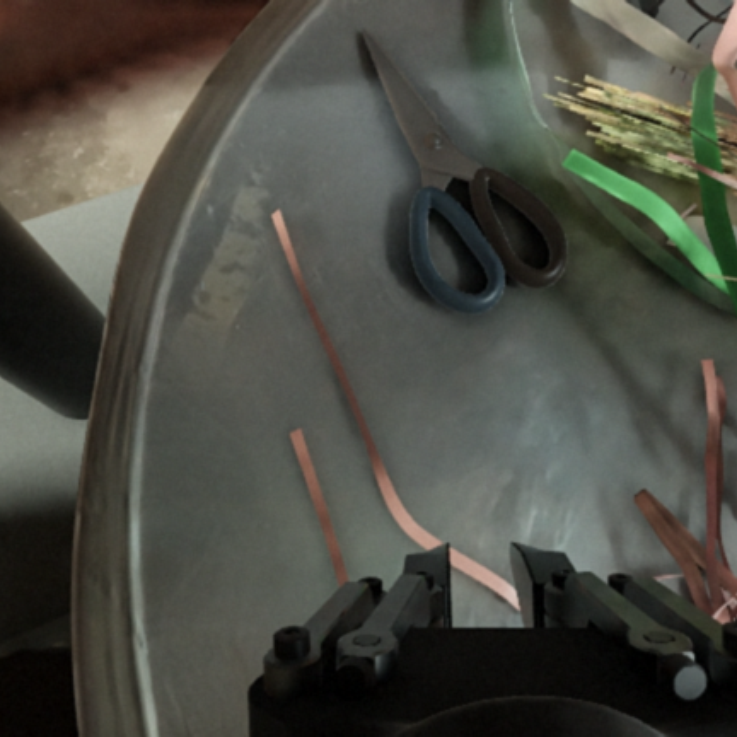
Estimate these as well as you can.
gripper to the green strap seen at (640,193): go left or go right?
right
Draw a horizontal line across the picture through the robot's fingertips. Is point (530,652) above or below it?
Below
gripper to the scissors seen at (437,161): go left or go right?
left
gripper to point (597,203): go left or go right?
right
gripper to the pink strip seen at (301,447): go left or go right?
left
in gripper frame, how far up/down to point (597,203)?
Up 15.3 cm
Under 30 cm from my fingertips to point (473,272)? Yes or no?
Yes
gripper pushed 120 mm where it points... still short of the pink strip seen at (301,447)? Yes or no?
No
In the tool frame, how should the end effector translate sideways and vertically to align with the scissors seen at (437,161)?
Left 1.6 cm, up 17.9 cm
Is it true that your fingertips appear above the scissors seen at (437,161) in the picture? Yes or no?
No
